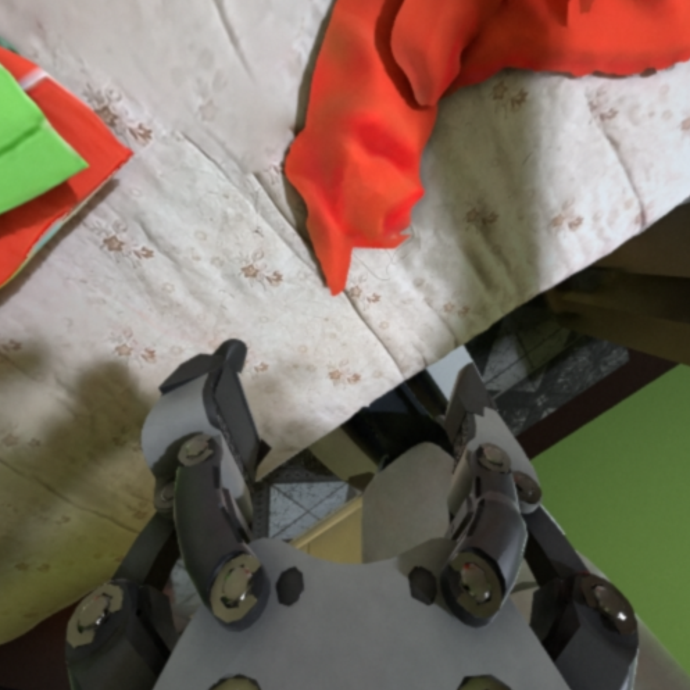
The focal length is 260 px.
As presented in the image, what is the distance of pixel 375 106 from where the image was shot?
20.4cm

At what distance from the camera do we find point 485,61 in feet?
0.748

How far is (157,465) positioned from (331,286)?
0.239 m

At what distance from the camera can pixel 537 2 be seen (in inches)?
8.88

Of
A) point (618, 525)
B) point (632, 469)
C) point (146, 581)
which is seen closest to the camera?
point (146, 581)

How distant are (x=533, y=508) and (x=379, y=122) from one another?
26.5 centimetres

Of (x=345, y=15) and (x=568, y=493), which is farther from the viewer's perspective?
(x=568, y=493)

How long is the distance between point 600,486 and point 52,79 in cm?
205.6

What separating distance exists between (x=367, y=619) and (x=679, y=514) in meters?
1.886

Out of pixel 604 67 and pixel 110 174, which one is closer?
pixel 110 174

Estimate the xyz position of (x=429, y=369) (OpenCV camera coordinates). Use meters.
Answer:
(0.252, 0.071, 0.775)

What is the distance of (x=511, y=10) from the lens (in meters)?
0.222

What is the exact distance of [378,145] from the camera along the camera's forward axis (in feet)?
0.736

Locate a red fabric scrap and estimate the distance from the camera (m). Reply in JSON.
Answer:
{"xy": [424, 35], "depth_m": 0.191}

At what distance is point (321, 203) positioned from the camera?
0.791 ft

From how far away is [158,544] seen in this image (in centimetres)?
6.7

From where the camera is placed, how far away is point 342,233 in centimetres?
26.6

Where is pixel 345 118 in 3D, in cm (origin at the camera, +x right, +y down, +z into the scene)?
(0.0, -18.4, 20.9)
